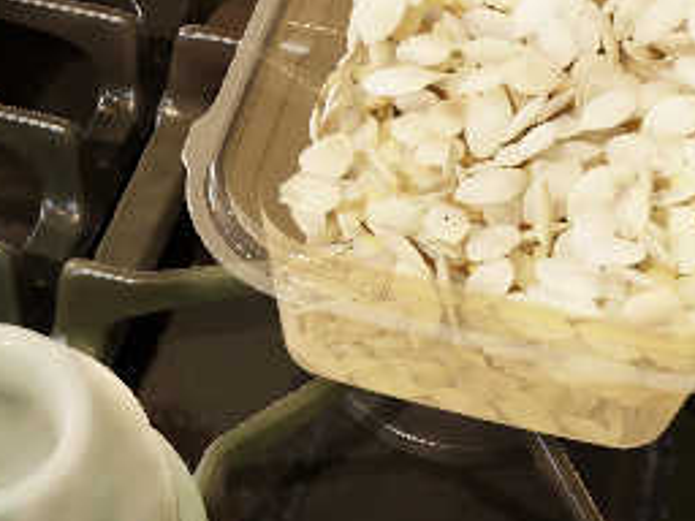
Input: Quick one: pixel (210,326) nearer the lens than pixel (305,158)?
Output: No
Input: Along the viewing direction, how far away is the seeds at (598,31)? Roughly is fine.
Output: 0.43 m
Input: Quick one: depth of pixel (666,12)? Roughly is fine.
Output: 0.43 m
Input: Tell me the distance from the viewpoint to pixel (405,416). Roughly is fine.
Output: 0.46 m
